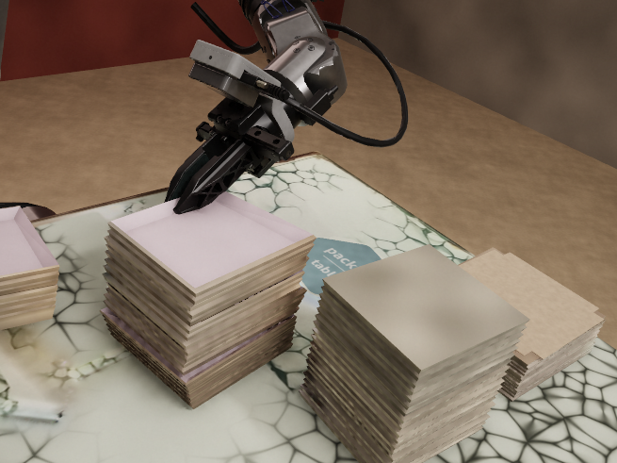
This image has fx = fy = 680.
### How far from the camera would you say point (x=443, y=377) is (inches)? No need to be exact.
17 inches

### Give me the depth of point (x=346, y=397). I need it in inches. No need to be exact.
19 inches

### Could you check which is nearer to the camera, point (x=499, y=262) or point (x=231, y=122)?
Point (x=231, y=122)

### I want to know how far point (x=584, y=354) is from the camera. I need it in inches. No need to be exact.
25 inches

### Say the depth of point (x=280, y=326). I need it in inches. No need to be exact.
22 inches

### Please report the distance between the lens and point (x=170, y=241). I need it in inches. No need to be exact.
20 inches

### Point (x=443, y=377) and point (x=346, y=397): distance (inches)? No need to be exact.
3 inches

